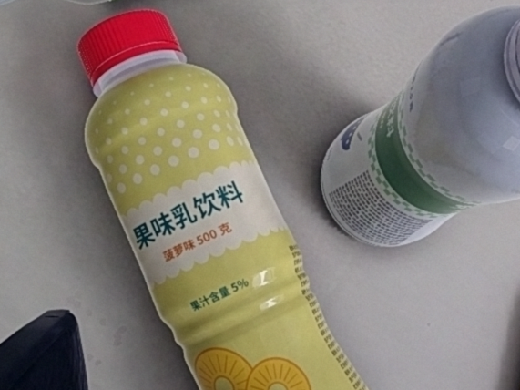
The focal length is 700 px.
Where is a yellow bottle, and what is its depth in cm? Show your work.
Position in the image: (267, 340)
Edges: (153, 300), (294, 241)
Apparent span = √((294 − 153)² + (300 − 241)²) = 153 px
True span ≈ 5.8 cm
Depth = focal length × true span / apparent span = 700 × 5.8 / 153 = 26.5 cm
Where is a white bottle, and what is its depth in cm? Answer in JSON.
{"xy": [388, 161], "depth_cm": 27.1}
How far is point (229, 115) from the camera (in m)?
0.281
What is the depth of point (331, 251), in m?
0.336
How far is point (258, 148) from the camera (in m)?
0.337
